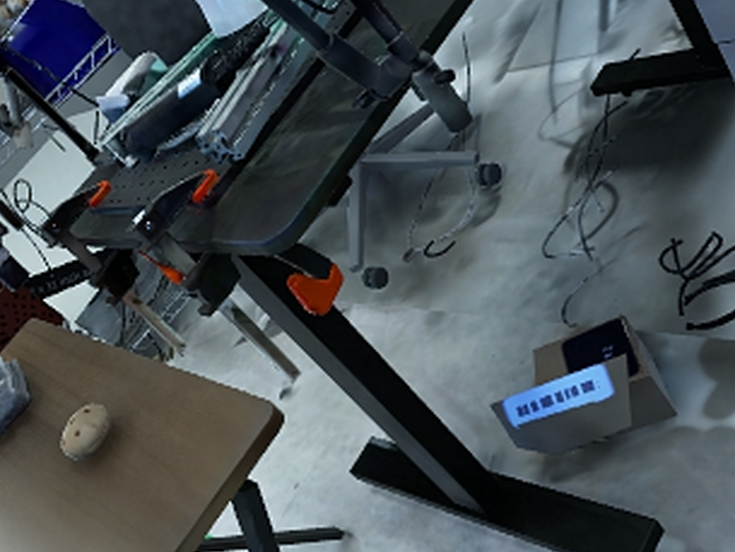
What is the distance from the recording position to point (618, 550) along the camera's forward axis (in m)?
1.153

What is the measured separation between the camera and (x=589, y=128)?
1.997m

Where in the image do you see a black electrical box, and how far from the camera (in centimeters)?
(145, 143), 103.6 centimeters

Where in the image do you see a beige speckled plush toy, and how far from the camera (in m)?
(80, 435), 0.794 m

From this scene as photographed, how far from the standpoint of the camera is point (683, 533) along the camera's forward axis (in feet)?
3.949

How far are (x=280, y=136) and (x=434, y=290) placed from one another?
3.535ft

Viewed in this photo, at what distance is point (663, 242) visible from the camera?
161.0cm

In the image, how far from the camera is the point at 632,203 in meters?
1.734

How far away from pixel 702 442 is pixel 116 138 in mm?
917

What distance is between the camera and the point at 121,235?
98.1cm

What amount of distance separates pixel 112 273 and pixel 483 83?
5.242ft

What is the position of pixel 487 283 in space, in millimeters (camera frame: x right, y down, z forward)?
(249, 16, 1834)

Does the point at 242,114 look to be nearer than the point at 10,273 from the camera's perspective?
No

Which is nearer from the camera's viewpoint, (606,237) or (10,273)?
(10,273)

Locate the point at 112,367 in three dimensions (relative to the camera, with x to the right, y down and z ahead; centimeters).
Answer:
(-27.2, 9.7, 92.0)

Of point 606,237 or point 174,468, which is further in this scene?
point 606,237

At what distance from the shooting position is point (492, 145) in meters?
2.198

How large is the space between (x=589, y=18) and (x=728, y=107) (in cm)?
68.9

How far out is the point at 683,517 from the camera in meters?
1.221
